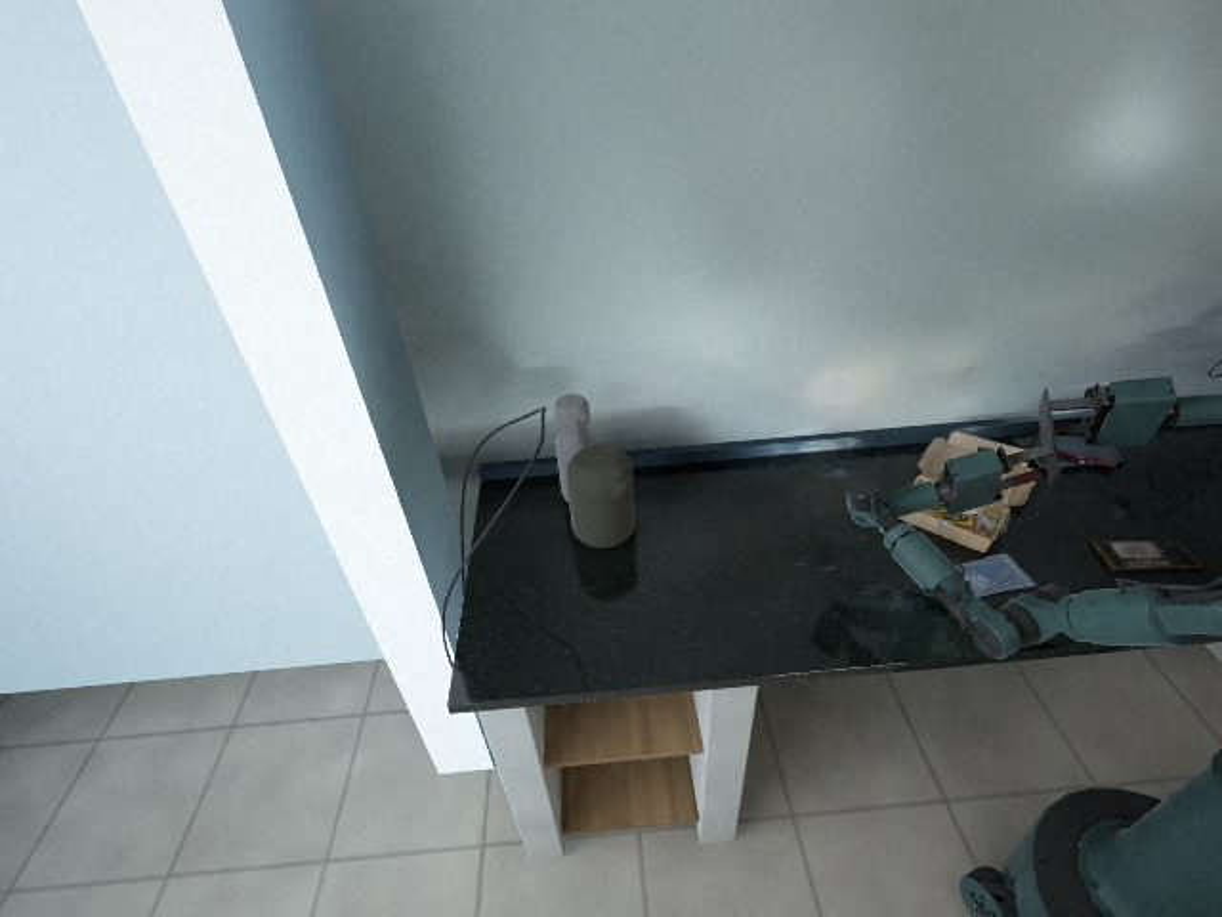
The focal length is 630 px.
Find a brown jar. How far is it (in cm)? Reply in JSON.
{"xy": [590, 511], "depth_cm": 121.6}
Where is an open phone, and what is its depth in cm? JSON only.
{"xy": [1175, 549], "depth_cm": 118.4}
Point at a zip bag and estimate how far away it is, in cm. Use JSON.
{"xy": [982, 577], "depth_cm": 114.5}
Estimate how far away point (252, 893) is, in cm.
155.6
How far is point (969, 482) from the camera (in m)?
1.02
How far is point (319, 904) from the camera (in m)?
1.53
